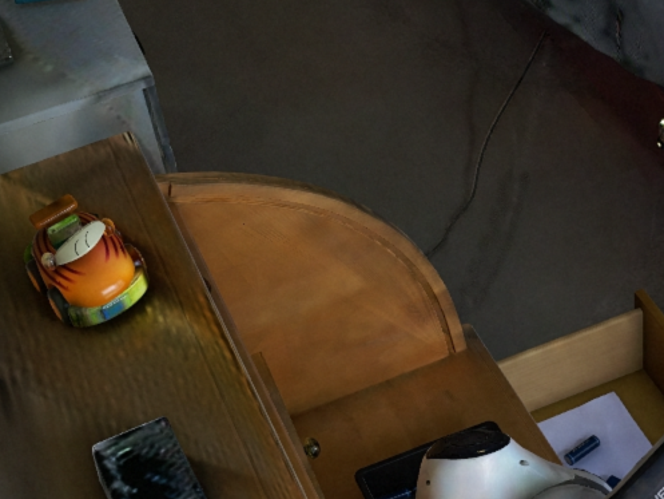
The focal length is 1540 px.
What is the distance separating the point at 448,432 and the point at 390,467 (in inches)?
4.30

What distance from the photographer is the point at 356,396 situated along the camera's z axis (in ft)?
5.873

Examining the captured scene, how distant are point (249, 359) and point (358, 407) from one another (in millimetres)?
440

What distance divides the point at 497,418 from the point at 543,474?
46.0cm

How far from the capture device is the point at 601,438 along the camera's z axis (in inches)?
74.38

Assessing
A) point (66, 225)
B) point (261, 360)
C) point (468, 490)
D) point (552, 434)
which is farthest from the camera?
point (552, 434)

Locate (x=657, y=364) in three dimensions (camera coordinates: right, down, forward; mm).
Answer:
(405, 143, 1911)

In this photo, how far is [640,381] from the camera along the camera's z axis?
1951 mm

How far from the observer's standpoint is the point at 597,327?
188.9cm

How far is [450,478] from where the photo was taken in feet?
4.133

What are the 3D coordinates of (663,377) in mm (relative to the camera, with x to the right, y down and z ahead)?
(411, 159, 1909)

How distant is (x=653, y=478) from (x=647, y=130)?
2.026 metres

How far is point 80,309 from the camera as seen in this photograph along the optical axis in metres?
1.304

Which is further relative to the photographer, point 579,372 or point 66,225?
point 579,372

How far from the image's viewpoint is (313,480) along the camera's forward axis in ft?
4.630

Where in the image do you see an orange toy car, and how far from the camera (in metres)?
(84, 270), 1.307 metres

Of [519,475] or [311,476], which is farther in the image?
[311,476]

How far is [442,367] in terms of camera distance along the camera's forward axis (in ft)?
5.923
